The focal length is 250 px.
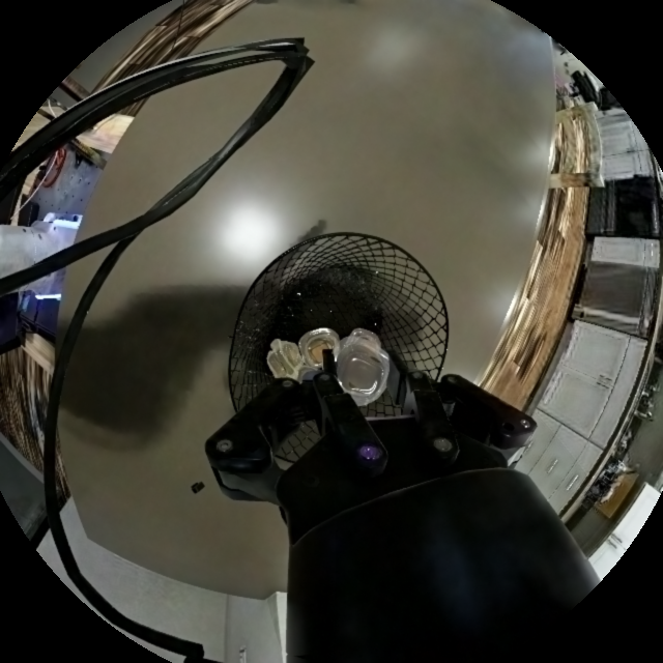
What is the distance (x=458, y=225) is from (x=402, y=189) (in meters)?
0.09

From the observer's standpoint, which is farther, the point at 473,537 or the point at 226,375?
the point at 226,375

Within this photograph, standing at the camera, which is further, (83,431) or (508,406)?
(83,431)

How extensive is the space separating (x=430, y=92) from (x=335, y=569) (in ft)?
1.55

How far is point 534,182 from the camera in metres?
0.30

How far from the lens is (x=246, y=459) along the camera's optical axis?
72mm

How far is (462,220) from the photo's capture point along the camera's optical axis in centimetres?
29.2

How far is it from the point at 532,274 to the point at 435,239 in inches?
70.54

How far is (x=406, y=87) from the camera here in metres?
0.23

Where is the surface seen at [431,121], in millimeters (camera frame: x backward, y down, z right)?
(-251, -296, 141)

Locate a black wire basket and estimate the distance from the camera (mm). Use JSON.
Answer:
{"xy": [301, 282], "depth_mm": 271}

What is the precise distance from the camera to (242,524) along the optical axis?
0.35m

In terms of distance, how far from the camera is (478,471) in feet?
0.13

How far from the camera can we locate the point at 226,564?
0.38 meters

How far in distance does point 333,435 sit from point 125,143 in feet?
1.33

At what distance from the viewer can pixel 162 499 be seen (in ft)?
1.01

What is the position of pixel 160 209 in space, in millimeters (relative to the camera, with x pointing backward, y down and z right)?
(-72, -45, -64)

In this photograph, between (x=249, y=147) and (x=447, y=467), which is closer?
(x=447, y=467)
